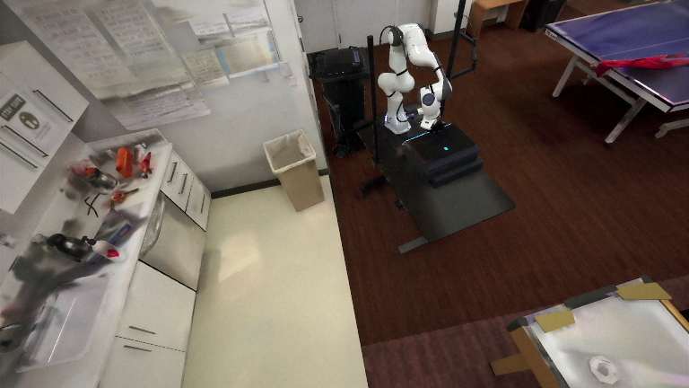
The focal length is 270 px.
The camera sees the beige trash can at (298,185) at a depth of 8 ft.
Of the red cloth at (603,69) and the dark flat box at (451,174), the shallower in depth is the dark flat box.
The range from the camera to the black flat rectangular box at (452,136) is 6 ft.
